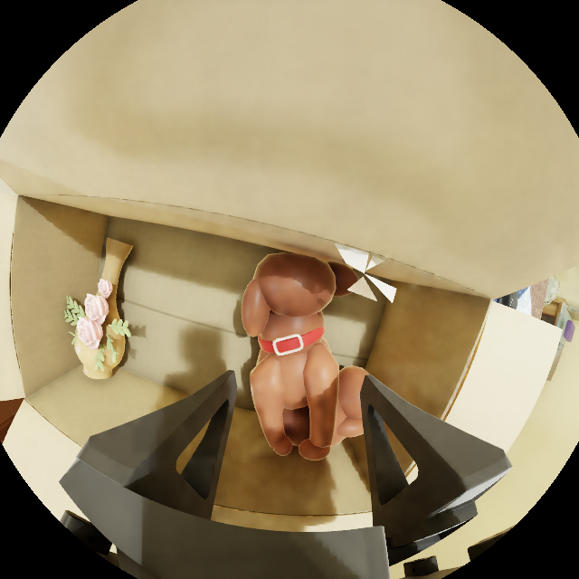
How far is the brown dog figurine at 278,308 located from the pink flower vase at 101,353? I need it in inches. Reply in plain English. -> The real-world distance between the brown dog figurine at 278,308 and the pink flower vase at 101,353 is approximately 5.6 inches.
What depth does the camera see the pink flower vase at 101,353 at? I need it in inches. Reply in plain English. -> The range from the camera to the pink flower vase at 101,353 is 4.9 inches.
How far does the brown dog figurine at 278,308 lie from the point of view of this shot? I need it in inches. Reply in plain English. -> The distance between the lens and the brown dog figurine at 278,308 is 4.5 inches.
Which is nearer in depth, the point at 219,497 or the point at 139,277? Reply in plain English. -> In the comparison between the point at 219,497 and the point at 139,277, the closer to the camera is the point at 219,497.
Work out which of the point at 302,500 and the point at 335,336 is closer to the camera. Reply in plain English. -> Between the point at 302,500 and the point at 335,336, the one that comes first in depth is the point at 302,500.
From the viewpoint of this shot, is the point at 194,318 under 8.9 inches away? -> yes
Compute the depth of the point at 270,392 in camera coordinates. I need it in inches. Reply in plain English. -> The depth of the point at 270,392 is 4.7 inches.
